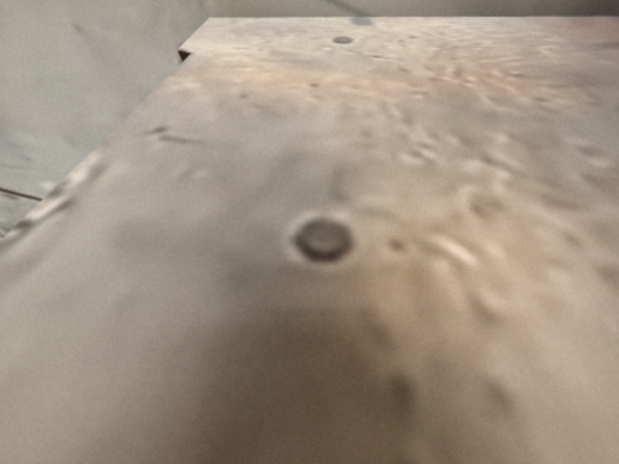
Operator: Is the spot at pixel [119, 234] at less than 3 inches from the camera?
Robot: Yes.
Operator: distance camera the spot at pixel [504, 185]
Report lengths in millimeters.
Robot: I'd say 41 millimeters.
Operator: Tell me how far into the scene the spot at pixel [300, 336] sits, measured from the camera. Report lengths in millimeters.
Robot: Roughly 29 millimeters from the viewpoint.
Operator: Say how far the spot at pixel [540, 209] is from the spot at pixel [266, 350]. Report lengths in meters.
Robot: That's roughly 0.045 meters.
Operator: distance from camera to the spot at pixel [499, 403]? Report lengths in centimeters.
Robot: Maybe 2.3 centimeters.
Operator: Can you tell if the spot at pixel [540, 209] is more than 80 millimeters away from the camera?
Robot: No.
